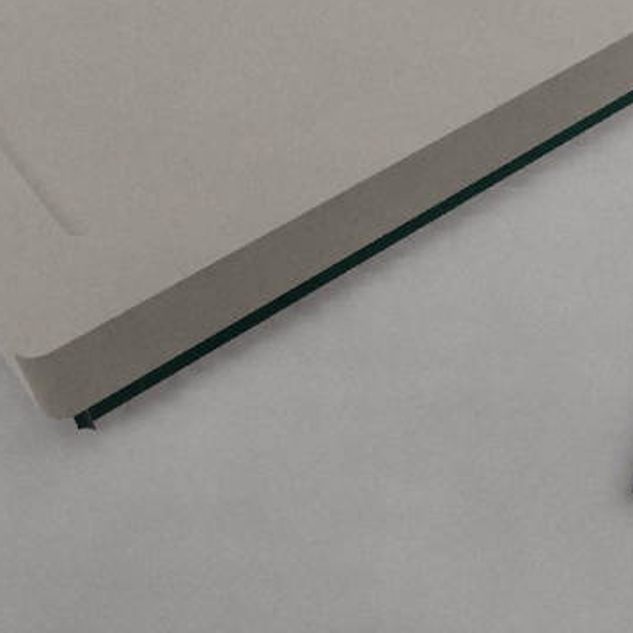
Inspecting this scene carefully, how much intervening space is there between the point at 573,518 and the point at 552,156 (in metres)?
0.060

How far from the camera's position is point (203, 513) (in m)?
0.120

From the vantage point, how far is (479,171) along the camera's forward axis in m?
0.134

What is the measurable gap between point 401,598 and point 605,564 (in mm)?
24

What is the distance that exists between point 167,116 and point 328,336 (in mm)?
35

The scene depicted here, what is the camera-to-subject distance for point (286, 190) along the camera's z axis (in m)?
0.118

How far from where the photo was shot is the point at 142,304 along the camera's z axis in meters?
0.110

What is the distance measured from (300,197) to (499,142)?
0.031 metres

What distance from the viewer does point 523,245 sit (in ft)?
0.468

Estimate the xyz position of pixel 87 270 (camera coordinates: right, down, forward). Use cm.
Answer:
(-2.5, -0.5, 11.2)

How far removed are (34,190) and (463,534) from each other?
6.5 centimetres

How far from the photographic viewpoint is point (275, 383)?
0.130 metres

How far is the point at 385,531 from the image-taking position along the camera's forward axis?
118 millimetres

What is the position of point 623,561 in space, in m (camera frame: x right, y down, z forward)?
(0.035, 0.028, 0.115)

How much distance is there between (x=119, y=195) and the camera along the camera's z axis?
0.403ft

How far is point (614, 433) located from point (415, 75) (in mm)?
52

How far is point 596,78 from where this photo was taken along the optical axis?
136mm

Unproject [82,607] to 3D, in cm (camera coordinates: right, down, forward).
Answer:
(-2.6, 3.2, 11.4)
